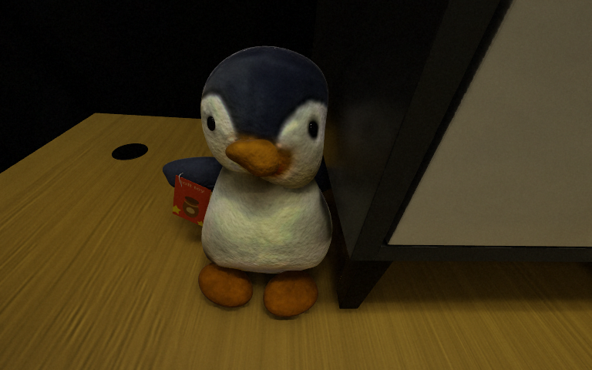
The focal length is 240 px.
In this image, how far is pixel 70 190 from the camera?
1.117 feet

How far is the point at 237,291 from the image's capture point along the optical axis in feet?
0.740

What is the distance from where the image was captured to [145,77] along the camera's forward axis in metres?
0.571

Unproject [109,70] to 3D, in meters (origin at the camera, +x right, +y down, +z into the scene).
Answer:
(-0.466, -0.285, 0.595)

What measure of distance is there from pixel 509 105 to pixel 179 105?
0.646 metres

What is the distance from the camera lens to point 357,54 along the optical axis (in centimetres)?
15.0

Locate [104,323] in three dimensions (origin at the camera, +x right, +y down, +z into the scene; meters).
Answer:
(-0.172, 0.124, 0.214)

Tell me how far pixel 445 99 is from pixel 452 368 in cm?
24.1

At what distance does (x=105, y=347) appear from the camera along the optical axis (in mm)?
201

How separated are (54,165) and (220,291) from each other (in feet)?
1.240

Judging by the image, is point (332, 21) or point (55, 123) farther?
point (55, 123)

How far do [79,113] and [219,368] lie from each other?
815 millimetres

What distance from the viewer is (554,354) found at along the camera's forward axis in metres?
0.223

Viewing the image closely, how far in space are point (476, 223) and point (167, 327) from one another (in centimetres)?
25.6

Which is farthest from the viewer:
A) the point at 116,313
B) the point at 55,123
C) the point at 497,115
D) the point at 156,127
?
the point at 55,123

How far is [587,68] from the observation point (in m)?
0.082

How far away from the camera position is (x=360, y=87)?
0.142 meters

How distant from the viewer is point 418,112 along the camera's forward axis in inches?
3.55

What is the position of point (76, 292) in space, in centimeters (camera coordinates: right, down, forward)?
(-21.4, 10.5, 23.3)

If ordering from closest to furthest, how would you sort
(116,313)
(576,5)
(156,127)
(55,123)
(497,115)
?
(576,5), (497,115), (116,313), (156,127), (55,123)

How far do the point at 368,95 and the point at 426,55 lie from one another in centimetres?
5.1

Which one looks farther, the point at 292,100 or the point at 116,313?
the point at 116,313

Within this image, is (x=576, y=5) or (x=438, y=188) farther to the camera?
(x=438, y=188)
